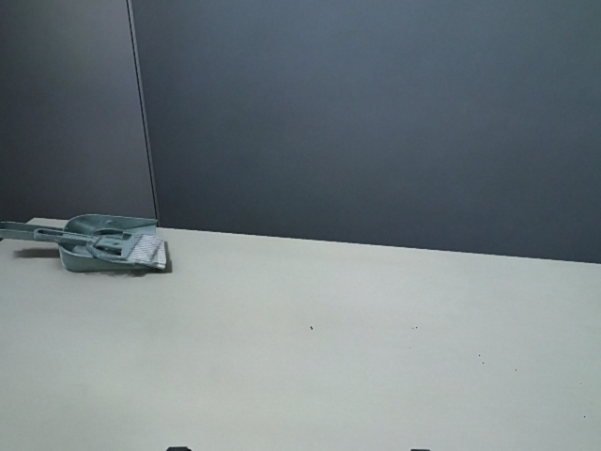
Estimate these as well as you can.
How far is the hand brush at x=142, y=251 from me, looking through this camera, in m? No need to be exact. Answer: 0.61
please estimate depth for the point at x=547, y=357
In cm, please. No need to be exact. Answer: 50
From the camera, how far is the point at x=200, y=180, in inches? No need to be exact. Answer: 41
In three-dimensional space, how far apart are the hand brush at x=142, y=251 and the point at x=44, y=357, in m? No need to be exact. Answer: 0.17
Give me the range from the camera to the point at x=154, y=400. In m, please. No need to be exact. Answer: 0.42
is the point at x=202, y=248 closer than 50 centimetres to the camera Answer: no
